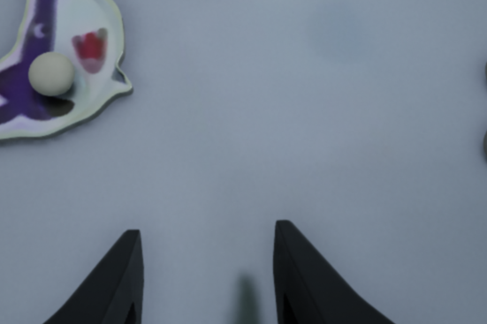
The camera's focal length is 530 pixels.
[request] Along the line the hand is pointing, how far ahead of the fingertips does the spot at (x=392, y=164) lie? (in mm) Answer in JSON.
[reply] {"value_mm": 37}
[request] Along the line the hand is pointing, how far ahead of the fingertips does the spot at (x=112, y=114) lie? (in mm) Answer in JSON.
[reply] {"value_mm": 50}
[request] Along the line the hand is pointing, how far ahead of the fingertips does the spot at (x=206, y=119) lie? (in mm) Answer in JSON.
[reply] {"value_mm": 48}
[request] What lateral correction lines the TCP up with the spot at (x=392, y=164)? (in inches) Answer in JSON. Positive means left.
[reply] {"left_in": -2.1}
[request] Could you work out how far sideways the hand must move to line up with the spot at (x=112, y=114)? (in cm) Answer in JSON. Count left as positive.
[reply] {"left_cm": 2.8}
